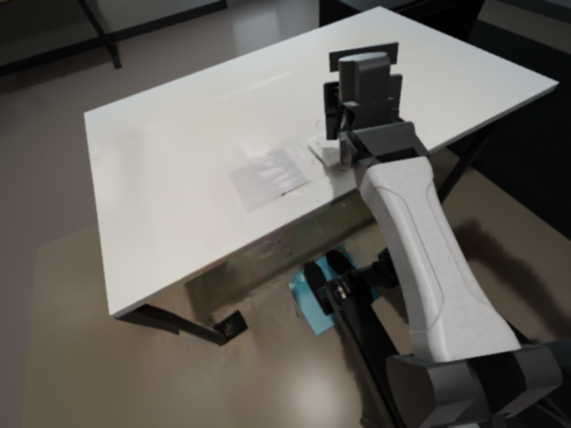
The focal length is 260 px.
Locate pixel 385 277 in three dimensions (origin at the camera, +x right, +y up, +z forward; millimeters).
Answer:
(294, -187, 748)

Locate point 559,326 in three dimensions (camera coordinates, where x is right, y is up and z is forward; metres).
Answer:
(1.143, -0.470, 1.066)

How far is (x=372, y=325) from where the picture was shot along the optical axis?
2.078 ft

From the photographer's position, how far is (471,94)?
30.32 inches

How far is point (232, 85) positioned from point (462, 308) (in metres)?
0.97

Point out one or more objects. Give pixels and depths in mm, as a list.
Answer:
- white switch [312, 141]: 686 mm

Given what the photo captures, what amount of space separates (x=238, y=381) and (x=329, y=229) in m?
0.83

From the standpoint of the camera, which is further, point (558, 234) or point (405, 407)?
point (558, 234)

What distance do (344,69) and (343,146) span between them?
3.54 inches

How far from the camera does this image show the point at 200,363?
1123 mm

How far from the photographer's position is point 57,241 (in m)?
1.57

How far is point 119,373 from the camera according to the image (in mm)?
1133

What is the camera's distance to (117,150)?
79.2cm

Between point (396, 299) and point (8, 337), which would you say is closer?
point (396, 299)

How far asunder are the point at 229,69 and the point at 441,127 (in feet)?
2.57

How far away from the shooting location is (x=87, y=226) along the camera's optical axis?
5.265ft

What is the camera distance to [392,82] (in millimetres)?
408

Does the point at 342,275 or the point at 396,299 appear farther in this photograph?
the point at 396,299
